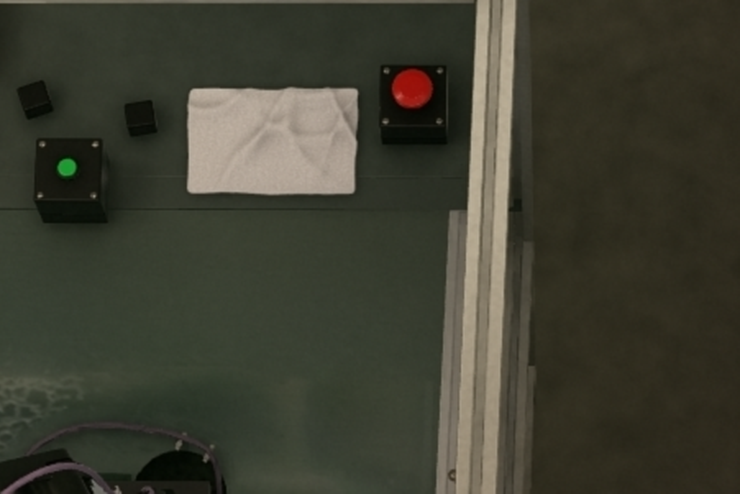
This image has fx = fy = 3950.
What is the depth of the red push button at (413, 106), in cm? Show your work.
True span ≈ 8.4 cm
Edge pixels: (413, 64), (413, 144)
Span in the image = 144 − 64 = 80 px
Distance from the camera = focal length × true span / span in the image = 3950 × 8.4 / 80 = 414.8 cm
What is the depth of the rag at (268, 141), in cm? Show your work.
True span ≈ 17.1 cm
Edge pixels: (188, 141), (355, 141)
Span in the image = 355 − 188 = 167 px
Distance from the camera = focal length × true span / span in the image = 3950 × 17.1 / 167 = 404.5 cm
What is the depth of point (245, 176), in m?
4.033
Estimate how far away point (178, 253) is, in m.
4.023
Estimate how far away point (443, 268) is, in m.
3.994
